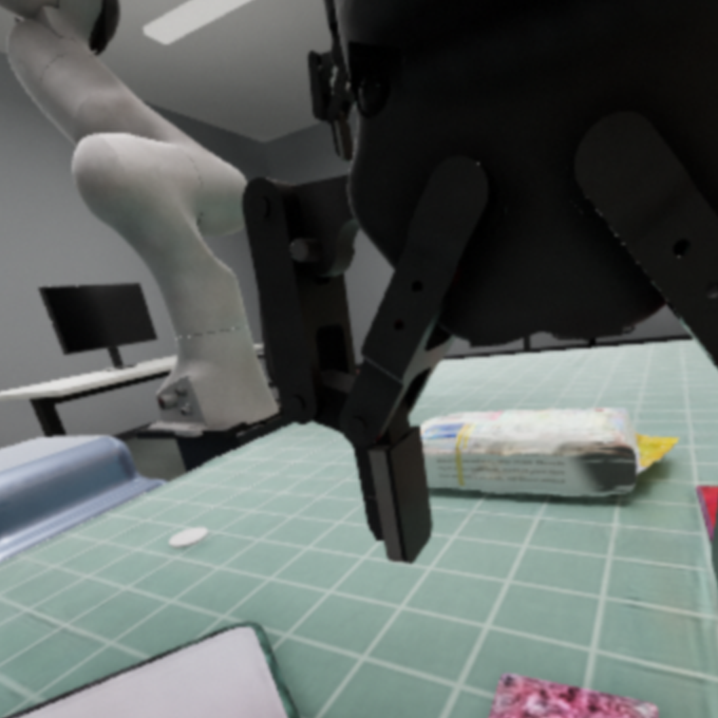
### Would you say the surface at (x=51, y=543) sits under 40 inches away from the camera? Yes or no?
yes

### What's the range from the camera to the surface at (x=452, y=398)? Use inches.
27.5 inches

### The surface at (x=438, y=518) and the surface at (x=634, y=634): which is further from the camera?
the surface at (x=438, y=518)

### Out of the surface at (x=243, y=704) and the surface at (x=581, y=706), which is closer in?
the surface at (x=581, y=706)

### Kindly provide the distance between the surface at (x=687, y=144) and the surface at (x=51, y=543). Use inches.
19.2 inches

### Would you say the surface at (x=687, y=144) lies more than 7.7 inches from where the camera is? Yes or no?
no

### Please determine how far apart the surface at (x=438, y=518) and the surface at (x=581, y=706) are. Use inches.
7.0 inches

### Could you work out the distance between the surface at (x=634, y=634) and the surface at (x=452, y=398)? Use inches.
20.9 inches

